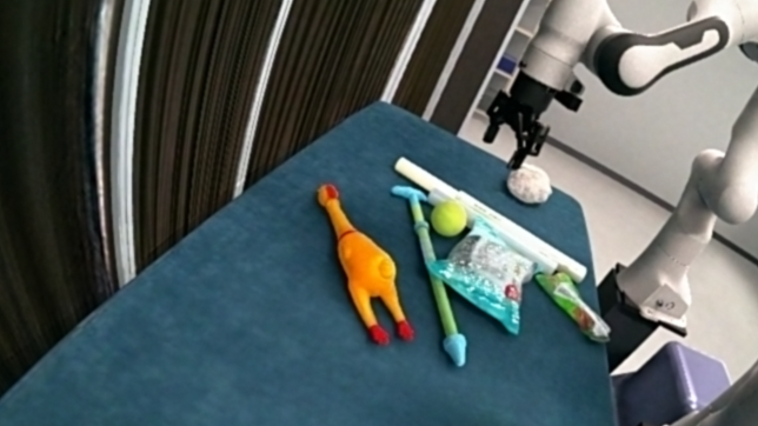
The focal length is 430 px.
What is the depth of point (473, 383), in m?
0.547
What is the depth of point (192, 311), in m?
0.452
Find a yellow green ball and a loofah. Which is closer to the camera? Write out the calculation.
Yellow green ball: at (454, 214), depth: about 78.4 cm
Loofah: at (526, 191), depth: about 106.3 cm
Depths: 78.4 < 106.3
Closer to the camera: yellow green ball
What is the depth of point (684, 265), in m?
0.828
